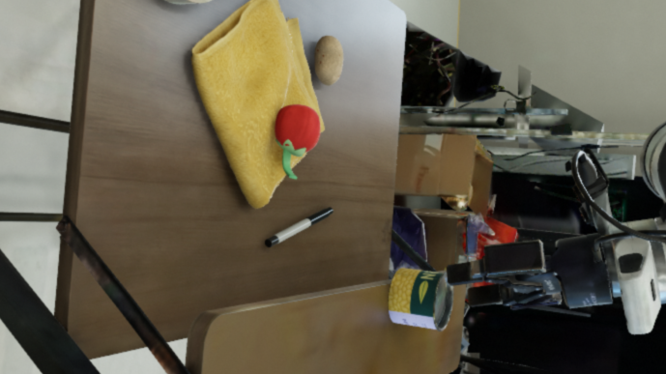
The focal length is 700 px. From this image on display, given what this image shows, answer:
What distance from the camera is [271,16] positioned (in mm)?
747

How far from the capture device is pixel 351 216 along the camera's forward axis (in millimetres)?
982

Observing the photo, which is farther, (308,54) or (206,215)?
(308,54)

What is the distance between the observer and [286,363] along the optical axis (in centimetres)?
59.7

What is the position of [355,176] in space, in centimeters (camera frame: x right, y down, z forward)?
(3.2, -1.5, 98.6)

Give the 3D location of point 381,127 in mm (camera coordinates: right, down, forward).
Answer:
(73, -90, 1056)

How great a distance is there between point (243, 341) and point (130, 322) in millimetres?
82

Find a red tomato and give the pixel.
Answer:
(297,141)

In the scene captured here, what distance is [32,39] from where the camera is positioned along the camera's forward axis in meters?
1.353

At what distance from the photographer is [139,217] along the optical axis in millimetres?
618

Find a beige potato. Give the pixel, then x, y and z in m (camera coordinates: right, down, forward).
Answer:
[331, 61], at (-0.002, -0.150, 0.845)

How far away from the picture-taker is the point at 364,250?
3.371 feet

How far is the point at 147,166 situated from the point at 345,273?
418 mm

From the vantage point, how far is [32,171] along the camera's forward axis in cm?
137.0

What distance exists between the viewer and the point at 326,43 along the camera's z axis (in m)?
0.841

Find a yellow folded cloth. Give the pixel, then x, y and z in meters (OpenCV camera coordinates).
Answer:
(256, 45), at (-0.077, -0.144, 0.727)

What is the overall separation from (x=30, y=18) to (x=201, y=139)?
2.734ft

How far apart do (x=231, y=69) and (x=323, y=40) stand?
0.191 meters

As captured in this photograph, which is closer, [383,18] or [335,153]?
[335,153]

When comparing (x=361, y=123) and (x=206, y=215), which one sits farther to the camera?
(x=361, y=123)
